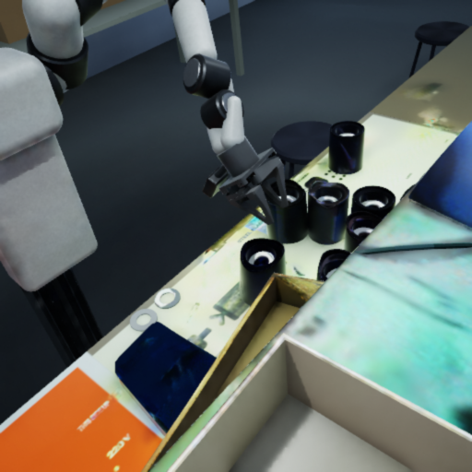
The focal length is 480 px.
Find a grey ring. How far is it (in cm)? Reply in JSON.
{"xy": [141, 312], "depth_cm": 101.5}
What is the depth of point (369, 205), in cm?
107.8
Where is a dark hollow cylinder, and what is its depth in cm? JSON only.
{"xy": [335, 217], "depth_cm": 106.2}
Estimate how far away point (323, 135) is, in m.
2.047
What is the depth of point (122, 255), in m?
2.311
